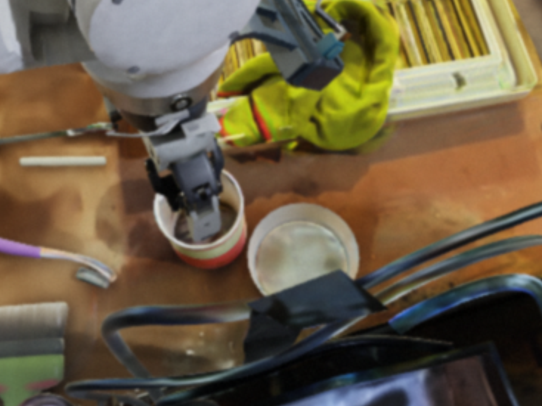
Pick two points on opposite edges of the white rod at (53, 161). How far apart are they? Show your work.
True size ≈ 9.0 cm
Edge pixels: (19, 162), (106, 160)
Apparent size = sqrt((106 - 19)^2 + (162 - 160)^2) = 87 px
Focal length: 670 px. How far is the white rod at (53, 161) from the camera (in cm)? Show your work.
Depth = focal length * true size / apparent size = 670 * 9.0 / 87 = 69.3 cm
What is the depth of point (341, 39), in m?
0.414
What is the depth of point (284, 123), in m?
0.636
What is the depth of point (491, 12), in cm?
69.8
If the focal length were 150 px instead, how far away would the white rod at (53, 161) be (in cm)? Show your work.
Depth = focal length * true size / apparent size = 150 * 9.0 / 87 = 15.5 cm
